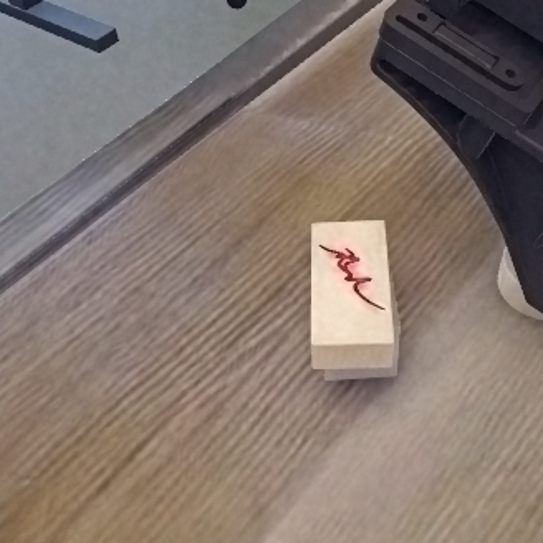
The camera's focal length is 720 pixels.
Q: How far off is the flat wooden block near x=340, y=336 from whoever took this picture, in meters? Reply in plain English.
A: The flat wooden block near x=340, y=336 sits about 0.241 meters away.
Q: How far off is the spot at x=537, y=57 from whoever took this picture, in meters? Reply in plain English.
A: The spot at x=537, y=57 sits about 0.219 meters away.
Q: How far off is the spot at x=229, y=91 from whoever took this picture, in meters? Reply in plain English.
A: The spot at x=229, y=91 sits about 0.418 meters away.
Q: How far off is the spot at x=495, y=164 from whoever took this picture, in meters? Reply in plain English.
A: The spot at x=495, y=164 sits about 0.239 meters away.
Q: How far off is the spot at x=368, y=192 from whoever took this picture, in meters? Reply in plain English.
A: The spot at x=368, y=192 sits about 0.363 meters away.
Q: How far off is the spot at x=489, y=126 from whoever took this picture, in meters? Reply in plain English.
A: The spot at x=489, y=126 sits about 0.210 meters away.
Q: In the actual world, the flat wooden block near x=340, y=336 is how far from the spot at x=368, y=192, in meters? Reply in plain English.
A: Somewhere around 0.138 meters.
